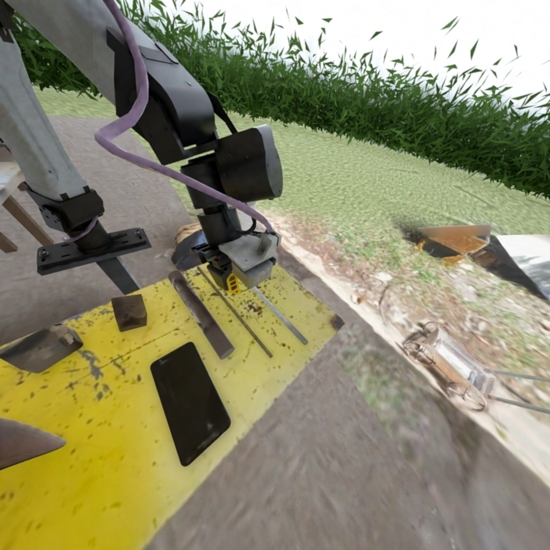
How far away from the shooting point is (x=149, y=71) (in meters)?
0.144

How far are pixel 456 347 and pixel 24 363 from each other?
1.986 m

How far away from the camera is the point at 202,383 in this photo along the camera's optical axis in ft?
0.894

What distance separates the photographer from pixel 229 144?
0.580 ft

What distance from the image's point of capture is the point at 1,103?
0.212 m

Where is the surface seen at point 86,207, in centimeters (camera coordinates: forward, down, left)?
(33.9, -13.6, 37.7)

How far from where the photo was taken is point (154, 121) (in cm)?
16.1

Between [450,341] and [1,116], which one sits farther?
[450,341]

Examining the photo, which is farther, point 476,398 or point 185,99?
point 476,398

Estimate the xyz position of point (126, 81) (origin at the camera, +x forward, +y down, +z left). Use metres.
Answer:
(0.151, -0.171, 0.132)

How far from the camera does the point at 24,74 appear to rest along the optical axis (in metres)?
0.217

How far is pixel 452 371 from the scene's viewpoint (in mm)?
1106

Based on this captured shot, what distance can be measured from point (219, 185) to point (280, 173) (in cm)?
8.0

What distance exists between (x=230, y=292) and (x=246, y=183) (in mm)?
170

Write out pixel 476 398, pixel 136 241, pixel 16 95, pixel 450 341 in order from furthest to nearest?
1. pixel 450 341
2. pixel 476 398
3. pixel 136 241
4. pixel 16 95

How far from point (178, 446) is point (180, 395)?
0.058 metres

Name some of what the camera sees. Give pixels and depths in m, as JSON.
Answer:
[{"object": "metal pipe", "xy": [187, 291], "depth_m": 0.356}, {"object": "grey block", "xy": [57, 347], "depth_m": 0.264}, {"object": "dark brown block", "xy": [129, 312], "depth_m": 0.306}, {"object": "flat grey blade", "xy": [296, 334], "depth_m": 0.360}, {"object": "black phone", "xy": [183, 400], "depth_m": 0.255}, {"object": "thin dark metal rod", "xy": [209, 282], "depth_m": 0.412}]

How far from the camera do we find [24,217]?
885mm
